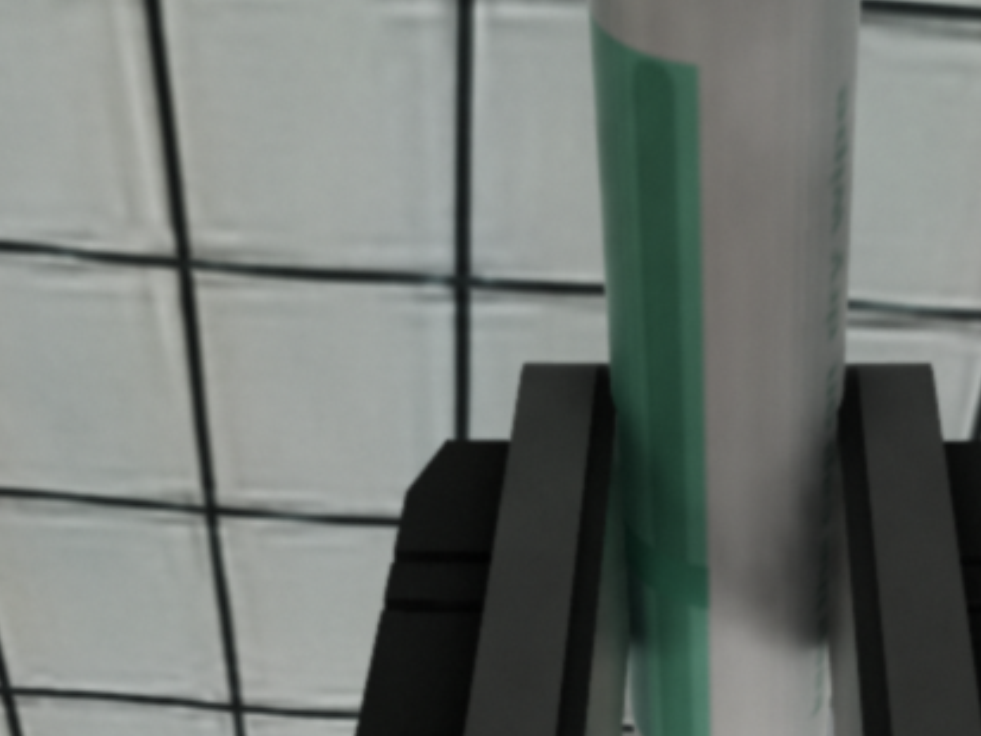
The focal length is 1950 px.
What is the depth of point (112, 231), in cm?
25.8
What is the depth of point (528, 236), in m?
0.26
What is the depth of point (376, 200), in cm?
25.5
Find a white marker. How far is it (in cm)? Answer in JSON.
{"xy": [758, 385], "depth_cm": 11.9}
